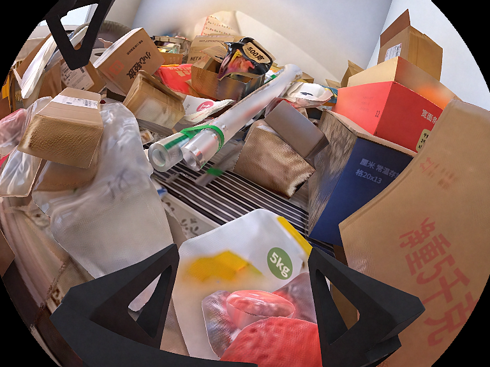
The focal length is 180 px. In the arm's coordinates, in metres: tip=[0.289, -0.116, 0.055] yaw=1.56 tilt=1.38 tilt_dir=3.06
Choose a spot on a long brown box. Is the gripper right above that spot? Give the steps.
Long brown box: at (67, 116)
Going straight down, the gripper lands at: (209, 301)
Offset right in the image ≈ -0.262 m
Offset up in the image ≈ 0.106 m
Image right, in the arm's axes = (cos(yaw), sin(yaw)) = (cos(1.56), sin(1.56)) = (0.011, 1.000)
Image up, in the arm's axes = (-sin(yaw), cos(yaw)) = (-1.000, 0.011)
Move = offset right * image right + offset up * image up = -0.262 * (0.011, 1.000) + 0.106 * (-1.000, 0.011) = (-0.109, -0.261) m
Goal = tip + move = (0.289, -0.116) + (-0.109, -0.261) = (0.180, -0.377) m
Length of the move = sqrt((-0.109)^2 + (-0.261)^2) = 0.283 m
Lined up (within 0.02 m)? 0.283 >= 0.02, so no
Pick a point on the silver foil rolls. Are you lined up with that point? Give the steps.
Silver foil rolls: at (196, 146)
Going straight down, the gripper lands at: (209, 301)
Offset right in the image ≈ -0.084 m
Offset up in the image ≈ 0.258 m
Image right, in the arm's axes = (cos(yaw), sin(yaw)) = (cos(1.56), sin(1.56)) = (0.011, 1.000)
Image up, in the arm's axes = (-sin(yaw), cos(yaw)) = (-1.000, 0.011)
Move = offset right * image right + offset up * image up = -0.084 * (0.011, 1.000) + 0.258 * (-1.000, 0.011) = (-0.259, -0.081) m
Goal = tip + move = (0.289, -0.116) + (-0.259, -0.081) = (0.030, -0.197) m
Length of the move = sqrt((-0.259)^2 + (-0.081)^2) = 0.271 m
Lined up (within 0.02 m)? 0.271 >= 0.02, so no
